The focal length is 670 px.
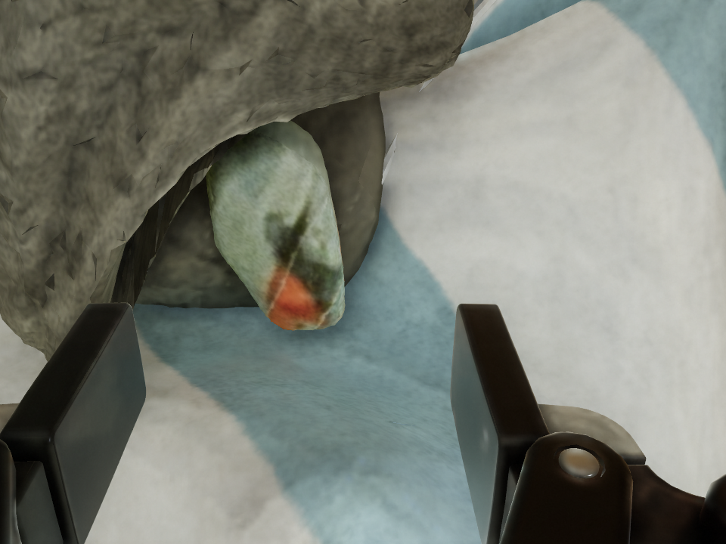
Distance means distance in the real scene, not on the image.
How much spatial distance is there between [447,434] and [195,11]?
0.122 m

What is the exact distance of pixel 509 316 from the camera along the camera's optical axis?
18.8 cm

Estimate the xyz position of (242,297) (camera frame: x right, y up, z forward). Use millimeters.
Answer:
(-39, -8, 219)

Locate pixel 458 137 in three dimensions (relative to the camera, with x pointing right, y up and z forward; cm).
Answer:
(2.8, 4.0, 20.2)

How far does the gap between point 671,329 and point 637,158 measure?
4.3cm

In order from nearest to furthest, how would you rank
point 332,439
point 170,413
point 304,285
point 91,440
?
point 91,440 → point 332,439 → point 170,413 → point 304,285

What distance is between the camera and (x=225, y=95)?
15.4 cm

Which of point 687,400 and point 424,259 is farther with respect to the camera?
point 424,259

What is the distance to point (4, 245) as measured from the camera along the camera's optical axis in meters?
0.150

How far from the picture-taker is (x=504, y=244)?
18.8 centimetres

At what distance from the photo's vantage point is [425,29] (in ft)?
0.584

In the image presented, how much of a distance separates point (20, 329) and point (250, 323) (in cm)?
7.8

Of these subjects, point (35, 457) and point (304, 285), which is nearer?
point (35, 457)

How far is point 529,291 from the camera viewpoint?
0.603ft

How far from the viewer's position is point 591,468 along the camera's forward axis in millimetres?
77

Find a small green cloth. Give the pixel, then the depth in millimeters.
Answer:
[281,209], 180 millimeters

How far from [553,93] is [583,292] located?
0.186ft

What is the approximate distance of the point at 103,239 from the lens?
15.3 centimetres
